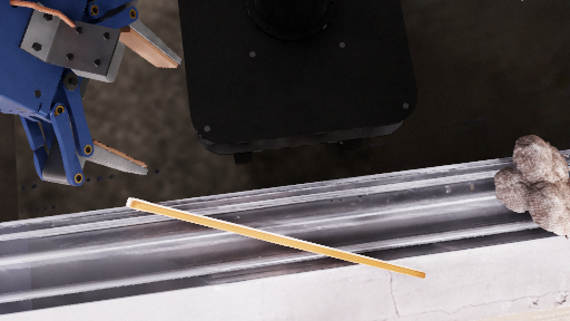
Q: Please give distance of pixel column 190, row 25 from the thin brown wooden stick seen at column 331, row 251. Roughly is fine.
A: 3 feet
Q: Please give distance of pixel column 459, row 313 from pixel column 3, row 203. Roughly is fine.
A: 4 feet
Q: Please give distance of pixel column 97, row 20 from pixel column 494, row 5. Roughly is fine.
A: 5 feet
